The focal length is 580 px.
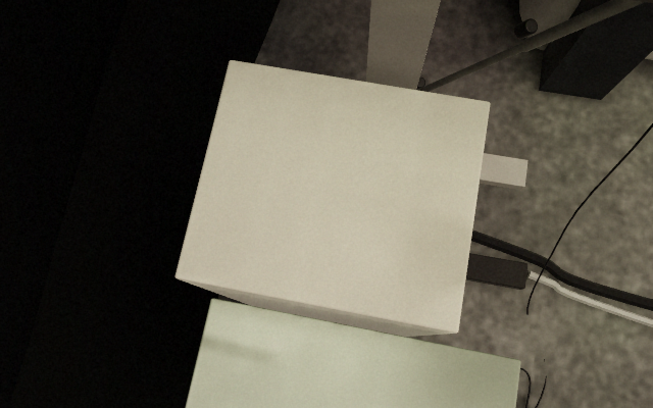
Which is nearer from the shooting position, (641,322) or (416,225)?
(416,225)

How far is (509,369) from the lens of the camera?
652 mm

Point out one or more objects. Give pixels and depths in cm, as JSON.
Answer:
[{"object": "black rectangular block", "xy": [509, 271], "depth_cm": 120.6}, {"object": "white box", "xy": [378, 188], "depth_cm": 66.4}]

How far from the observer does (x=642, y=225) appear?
1.247 metres

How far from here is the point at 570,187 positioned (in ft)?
4.176

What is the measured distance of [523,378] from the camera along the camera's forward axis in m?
1.184

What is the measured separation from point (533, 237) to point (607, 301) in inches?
7.83

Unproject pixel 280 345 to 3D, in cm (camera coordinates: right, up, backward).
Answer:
(-5.4, -16.3, -66.7)

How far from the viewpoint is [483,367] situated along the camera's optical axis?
65.3 cm

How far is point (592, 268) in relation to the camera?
123.0cm

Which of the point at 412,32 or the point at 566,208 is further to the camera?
the point at 566,208

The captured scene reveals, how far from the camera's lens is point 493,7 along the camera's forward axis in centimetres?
138.1

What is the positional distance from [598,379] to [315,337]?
0.790m

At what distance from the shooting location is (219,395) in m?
0.657

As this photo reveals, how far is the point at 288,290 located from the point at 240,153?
17.0 cm

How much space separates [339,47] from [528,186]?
54.0 centimetres

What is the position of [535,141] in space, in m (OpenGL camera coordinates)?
(0.469, 0.141, -1.300)

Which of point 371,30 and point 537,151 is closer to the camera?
point 371,30
